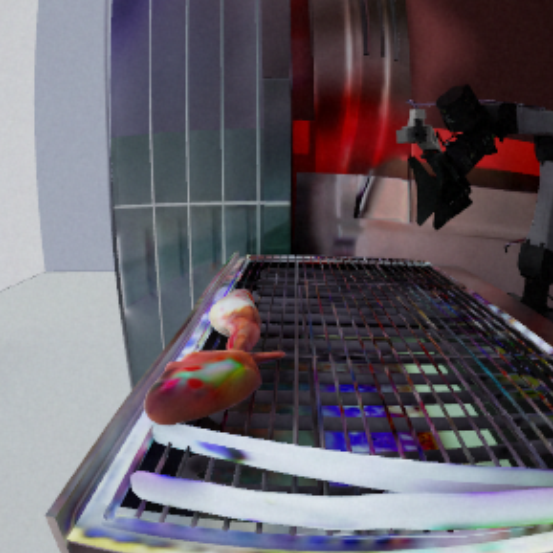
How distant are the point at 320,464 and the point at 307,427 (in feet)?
0.34

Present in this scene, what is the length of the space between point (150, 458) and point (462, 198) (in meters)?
0.62

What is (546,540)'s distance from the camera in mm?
160

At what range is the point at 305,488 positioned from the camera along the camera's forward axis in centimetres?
22.8

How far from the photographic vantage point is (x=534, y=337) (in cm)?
44.4

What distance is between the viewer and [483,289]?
691 mm

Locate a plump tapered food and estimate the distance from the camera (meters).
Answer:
[209, 372], 0.270 meters

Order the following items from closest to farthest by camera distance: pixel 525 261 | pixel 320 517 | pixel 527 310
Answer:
pixel 320 517
pixel 527 310
pixel 525 261

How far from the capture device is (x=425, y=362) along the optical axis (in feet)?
1.43

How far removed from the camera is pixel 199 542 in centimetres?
17.3

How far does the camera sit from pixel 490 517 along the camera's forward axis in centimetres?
14.7

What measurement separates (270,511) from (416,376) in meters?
0.27

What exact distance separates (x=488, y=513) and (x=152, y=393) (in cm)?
20.1

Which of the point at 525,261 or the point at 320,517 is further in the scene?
the point at 525,261

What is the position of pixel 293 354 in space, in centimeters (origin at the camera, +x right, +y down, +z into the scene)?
(1.7, 7.7, 40.3)

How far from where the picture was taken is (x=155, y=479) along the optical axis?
7.09 inches

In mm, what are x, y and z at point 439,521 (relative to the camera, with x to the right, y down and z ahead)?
(74, 105, 152)
